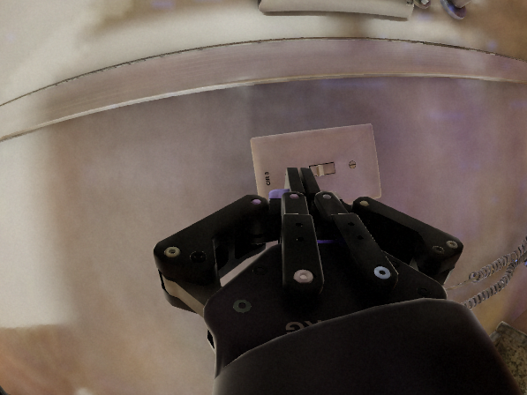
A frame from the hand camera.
<question>Exercise: find the lateral displacement from the fingertips to the telephone cord at (523, 249). (in centimeters) Round it. Digits only. Positive means right.</question>
<answer>35</answer>
<question>Does the robot need to move its hand up or down, as its camera sees things, to point at the telephone cord at (523, 249)?</question>
<answer>down</answer>
